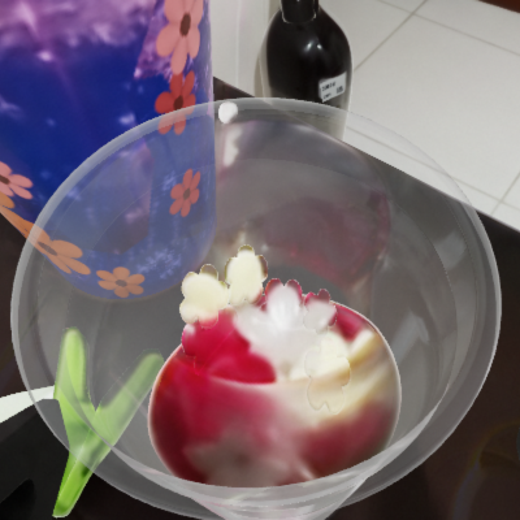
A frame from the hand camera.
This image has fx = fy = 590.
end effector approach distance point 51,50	1.0 inches
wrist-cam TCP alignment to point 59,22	left by 1.6 inches and up by 2.8 inches
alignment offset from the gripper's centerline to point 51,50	left by 1.7 inches and up by 2.6 inches
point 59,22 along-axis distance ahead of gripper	0.9 inches
